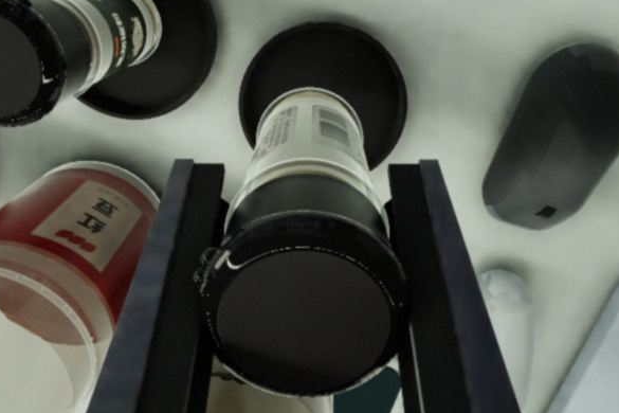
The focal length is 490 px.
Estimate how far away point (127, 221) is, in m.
0.244
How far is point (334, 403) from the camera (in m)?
0.316
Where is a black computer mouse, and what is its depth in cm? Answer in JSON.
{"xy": [568, 91], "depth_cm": 23.2}
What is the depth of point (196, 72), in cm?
25.7
